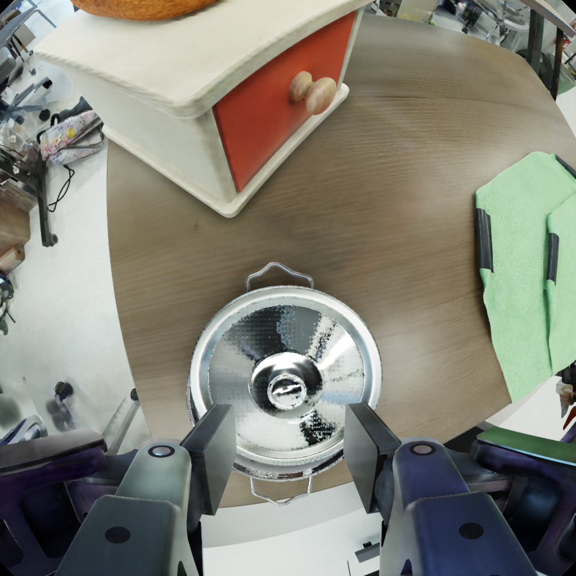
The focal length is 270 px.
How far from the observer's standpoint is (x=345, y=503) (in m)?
0.812

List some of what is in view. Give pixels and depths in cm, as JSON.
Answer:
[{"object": "office chair", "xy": [44, 117], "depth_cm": 89.4}]

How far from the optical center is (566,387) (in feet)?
0.779

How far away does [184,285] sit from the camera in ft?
0.539

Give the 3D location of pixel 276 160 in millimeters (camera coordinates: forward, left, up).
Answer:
(165, 8, 83)

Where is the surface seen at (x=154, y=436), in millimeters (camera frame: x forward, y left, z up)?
(153, 91, -102)

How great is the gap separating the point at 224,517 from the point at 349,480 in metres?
1.034

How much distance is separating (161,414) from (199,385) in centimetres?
5.9

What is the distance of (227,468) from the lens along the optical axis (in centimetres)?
7.1

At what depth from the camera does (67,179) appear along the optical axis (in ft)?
2.934

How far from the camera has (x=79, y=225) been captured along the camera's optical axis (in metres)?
0.877

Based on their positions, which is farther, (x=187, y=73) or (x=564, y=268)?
(x=564, y=268)

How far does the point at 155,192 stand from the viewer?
0.555ft

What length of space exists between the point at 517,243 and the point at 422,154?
0.117m

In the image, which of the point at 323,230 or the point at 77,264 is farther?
the point at 77,264

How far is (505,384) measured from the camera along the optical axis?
0.168 m

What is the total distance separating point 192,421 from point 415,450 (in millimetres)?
118
